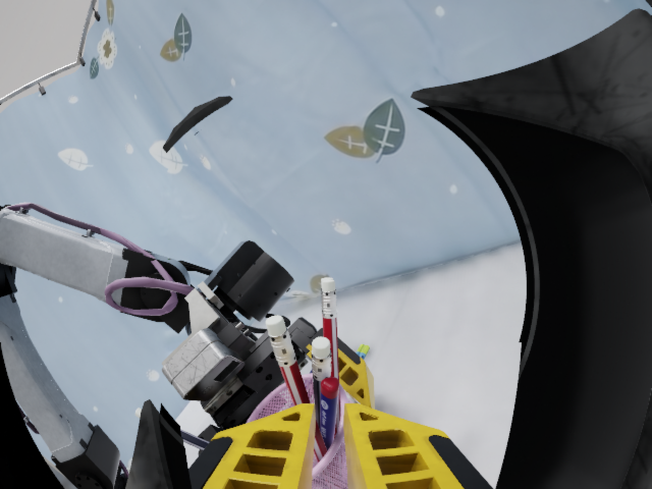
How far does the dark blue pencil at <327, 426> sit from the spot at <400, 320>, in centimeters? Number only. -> 23.1
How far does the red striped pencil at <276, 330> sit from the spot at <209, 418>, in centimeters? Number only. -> 42.3
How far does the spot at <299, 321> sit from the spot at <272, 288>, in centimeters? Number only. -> 7.4
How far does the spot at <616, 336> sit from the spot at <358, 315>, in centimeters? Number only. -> 39.0
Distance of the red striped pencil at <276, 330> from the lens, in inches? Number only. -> 3.7
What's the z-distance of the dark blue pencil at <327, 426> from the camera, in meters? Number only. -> 0.110
